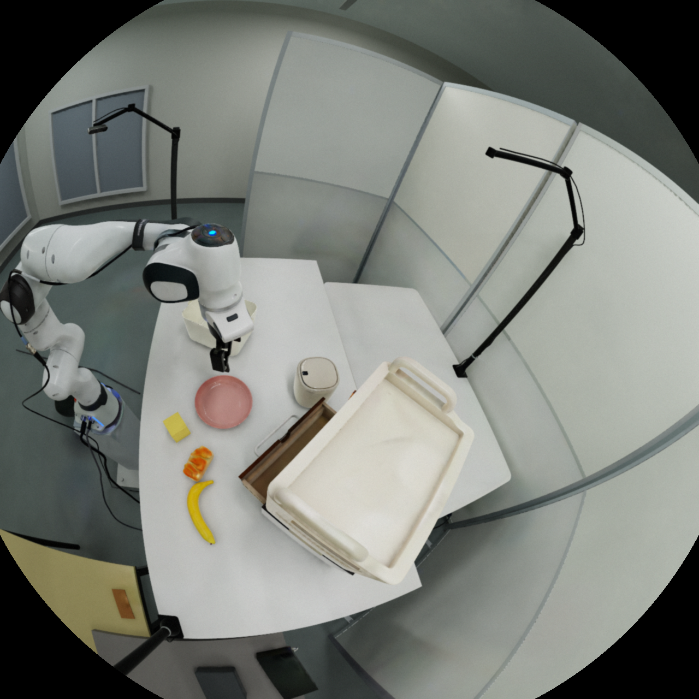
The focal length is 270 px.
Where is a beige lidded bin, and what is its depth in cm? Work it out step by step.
Pixel: (317, 372)
Opposite edges: (294, 382), (339, 382)
Size in the image = 339 - 294 = 45 px
Real size ≈ 14.9 cm
Depth = focal length × real size / size in the image = 270 × 14.9 / 45 = 89.4 cm
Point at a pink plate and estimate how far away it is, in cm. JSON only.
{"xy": [230, 400], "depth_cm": 85.1}
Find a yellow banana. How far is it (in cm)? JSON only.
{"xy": [193, 491], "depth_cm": 60.9}
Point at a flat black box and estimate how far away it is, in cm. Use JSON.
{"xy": [285, 651], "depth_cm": 39.7}
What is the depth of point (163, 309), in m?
0.983
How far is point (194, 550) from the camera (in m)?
0.526
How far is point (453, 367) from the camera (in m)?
1.281
